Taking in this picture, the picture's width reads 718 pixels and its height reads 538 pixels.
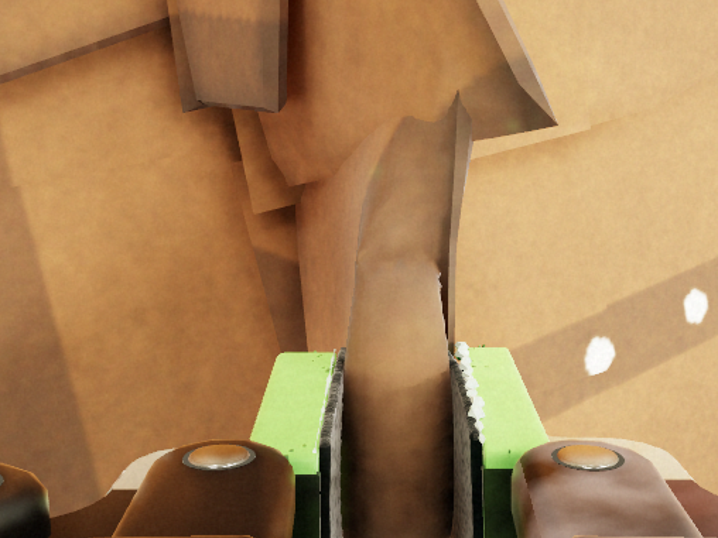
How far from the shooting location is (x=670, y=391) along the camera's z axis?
9.28 inches

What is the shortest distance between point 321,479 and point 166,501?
0.020 m

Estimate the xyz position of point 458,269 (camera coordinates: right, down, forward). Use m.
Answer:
(0.021, 0.000, 0.202)

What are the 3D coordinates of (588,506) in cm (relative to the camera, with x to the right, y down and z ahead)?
(1.6, 1.7, 6.6)

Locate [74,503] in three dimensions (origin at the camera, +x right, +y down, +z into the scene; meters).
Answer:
(-0.049, 0.041, 0.165)

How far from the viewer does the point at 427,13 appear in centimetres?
11.7

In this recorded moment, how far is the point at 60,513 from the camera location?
0.536 feet

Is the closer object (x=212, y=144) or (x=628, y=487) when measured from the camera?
(x=628, y=487)

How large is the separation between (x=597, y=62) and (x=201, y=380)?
115 millimetres

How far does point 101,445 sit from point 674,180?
0.152m

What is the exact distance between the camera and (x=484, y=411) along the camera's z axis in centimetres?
9.2

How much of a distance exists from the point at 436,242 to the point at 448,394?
0.020 meters

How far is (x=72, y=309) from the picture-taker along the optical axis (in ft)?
0.540

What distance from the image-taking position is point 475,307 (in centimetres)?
20.4

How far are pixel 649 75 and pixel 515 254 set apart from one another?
59mm

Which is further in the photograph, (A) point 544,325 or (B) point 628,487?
(A) point 544,325

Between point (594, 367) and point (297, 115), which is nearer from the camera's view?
point (297, 115)

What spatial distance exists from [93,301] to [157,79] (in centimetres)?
4.2

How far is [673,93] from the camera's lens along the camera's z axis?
23.5cm

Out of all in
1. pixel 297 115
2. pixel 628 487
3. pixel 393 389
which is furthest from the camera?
pixel 297 115

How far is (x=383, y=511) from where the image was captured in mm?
103

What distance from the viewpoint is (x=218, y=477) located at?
0.236 ft

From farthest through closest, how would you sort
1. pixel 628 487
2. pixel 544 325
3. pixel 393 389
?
pixel 544 325 → pixel 393 389 → pixel 628 487
